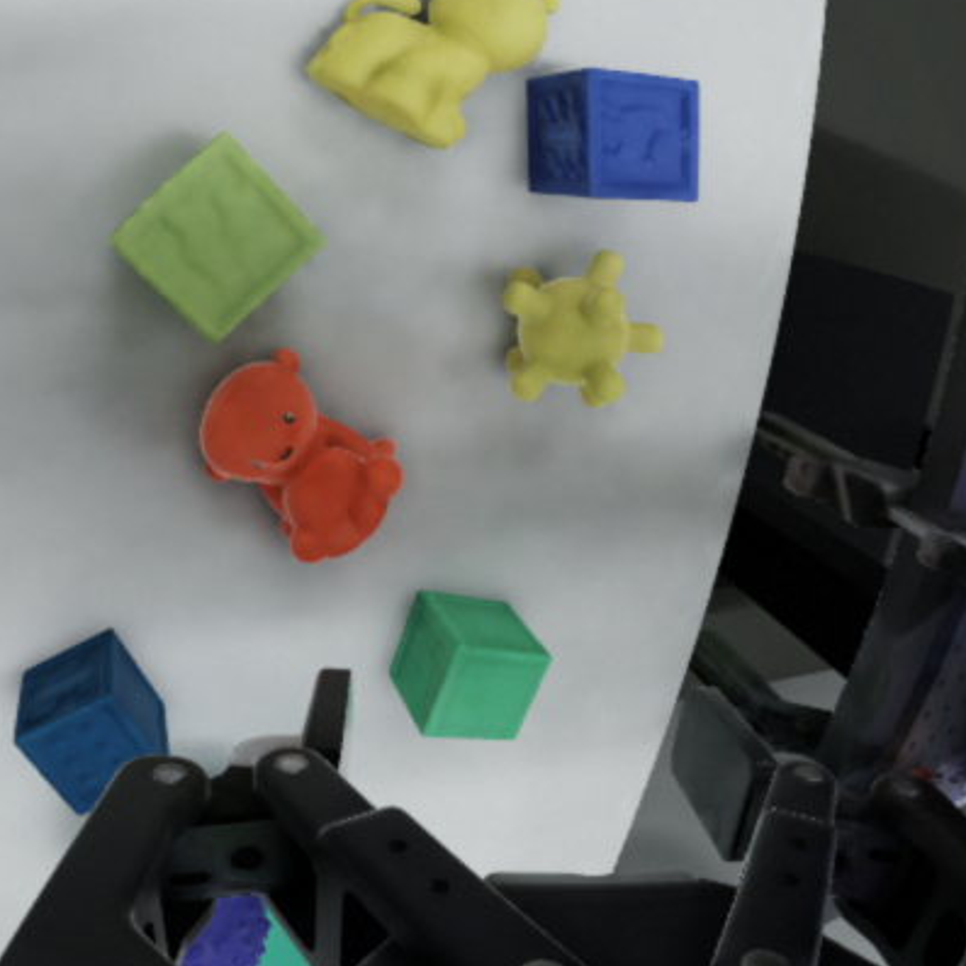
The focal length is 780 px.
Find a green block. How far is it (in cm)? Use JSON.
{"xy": [461, 655], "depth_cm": 35.6}
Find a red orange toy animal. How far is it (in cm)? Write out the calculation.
Pixel: (264, 402)
Endpoints: (221, 384), (376, 530)
Size in the image = sqrt((376 - 221)**2 + (530 - 384)**2) = 213 px
Physical size ~ 8.5 cm
Distance = focal length * physical size / size in the image = 780 * 8.5 / 213 = 31.1 cm
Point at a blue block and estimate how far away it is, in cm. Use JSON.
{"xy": [594, 115], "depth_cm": 25.0}
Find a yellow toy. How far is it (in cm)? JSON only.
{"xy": [465, 42], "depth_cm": 24.1}
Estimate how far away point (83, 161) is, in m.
0.25
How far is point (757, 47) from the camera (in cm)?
30.0
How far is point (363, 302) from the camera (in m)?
0.32
